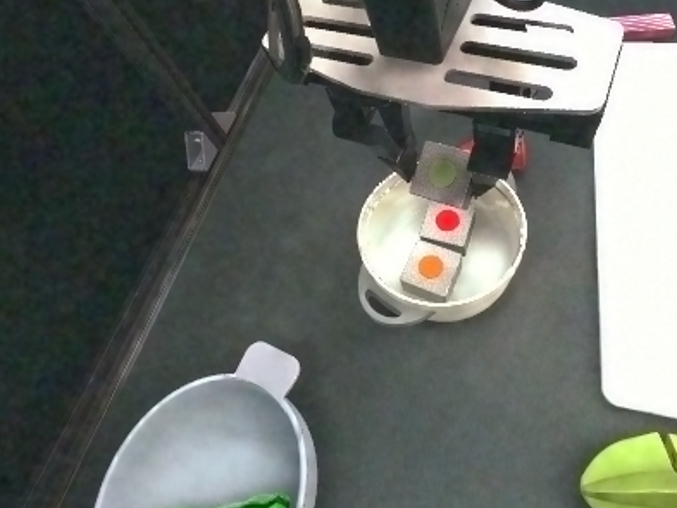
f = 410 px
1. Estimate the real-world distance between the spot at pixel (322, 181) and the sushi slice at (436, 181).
17 centimetres
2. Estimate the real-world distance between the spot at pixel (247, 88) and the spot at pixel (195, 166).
12 centimetres
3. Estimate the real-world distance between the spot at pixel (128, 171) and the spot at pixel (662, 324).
42 centimetres
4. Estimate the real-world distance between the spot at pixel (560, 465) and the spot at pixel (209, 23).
48 centimetres
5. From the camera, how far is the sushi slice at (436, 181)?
25 centimetres
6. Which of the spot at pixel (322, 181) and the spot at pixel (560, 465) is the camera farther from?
the spot at pixel (322, 181)
